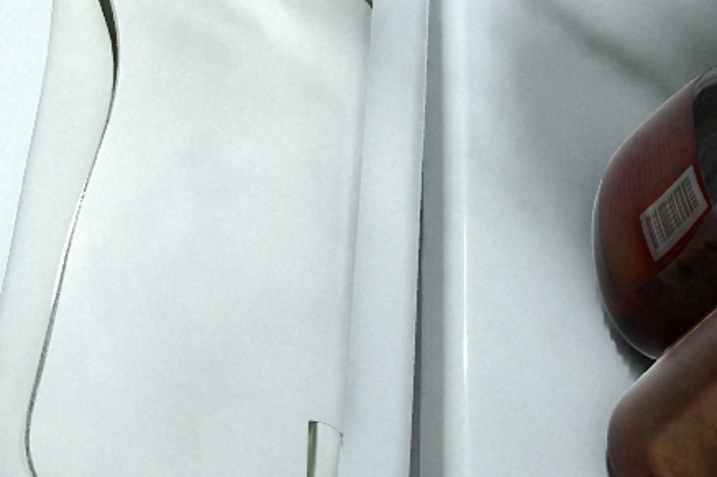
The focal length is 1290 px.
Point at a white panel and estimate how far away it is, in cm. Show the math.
Pixel: (273, 123)
Edge pixels: (83, 196), (355, 237)
Size in pixels = √((355 - 83)² + (237 - 196)²) = 275 px
Physical size ≈ 10.2 cm
Distance from the camera = focal length · physical size / size in pixels = 1290 · 10.2 / 275 = 47.8 cm
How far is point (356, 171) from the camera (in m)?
0.501
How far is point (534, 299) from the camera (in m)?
0.505
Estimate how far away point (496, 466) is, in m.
0.457
